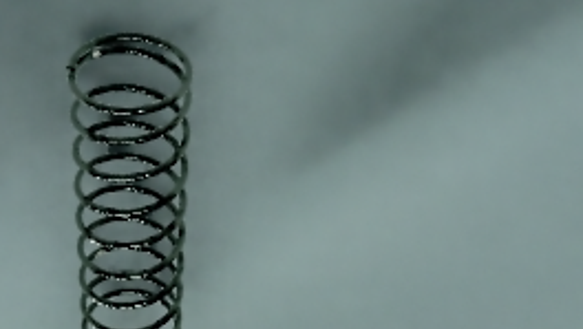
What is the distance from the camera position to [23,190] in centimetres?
15.2

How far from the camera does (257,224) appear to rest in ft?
0.53

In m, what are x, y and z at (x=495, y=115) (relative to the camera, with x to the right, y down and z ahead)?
(0.027, -0.007, 0.150)

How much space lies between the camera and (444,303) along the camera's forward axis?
17.6cm

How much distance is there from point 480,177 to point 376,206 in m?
0.01

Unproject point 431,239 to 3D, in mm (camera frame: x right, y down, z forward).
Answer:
(21, 11, 165)

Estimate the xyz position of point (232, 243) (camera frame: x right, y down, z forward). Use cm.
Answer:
(-0.9, 1.2, 16.3)

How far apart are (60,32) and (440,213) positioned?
0.06 m

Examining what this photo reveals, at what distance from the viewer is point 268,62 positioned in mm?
140

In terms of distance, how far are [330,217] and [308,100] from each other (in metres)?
0.02

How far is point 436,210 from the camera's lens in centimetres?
16.1

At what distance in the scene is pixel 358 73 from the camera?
14.3 cm

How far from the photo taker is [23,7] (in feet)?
0.43

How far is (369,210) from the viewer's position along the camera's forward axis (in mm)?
160

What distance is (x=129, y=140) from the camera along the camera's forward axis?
0.13 meters
